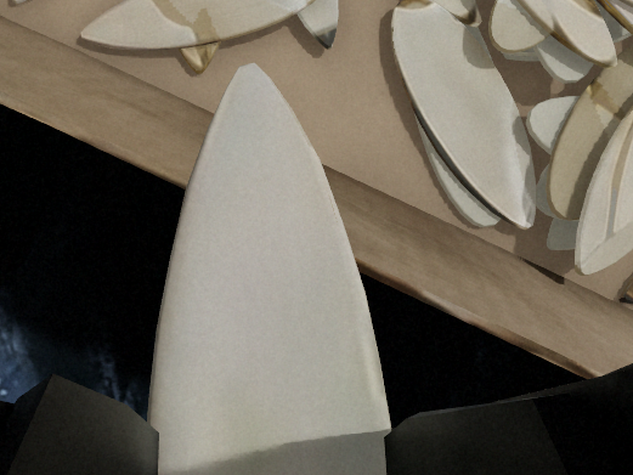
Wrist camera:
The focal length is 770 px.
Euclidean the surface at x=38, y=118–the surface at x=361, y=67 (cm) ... 14.3
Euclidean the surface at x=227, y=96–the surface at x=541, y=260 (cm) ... 19.4
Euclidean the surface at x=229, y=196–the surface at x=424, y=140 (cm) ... 17.9
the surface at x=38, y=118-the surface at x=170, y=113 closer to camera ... surface at x=38, y=118
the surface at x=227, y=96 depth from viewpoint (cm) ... 9.7
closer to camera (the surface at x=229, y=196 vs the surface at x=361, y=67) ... surface at x=229, y=196
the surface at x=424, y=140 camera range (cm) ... 26.6
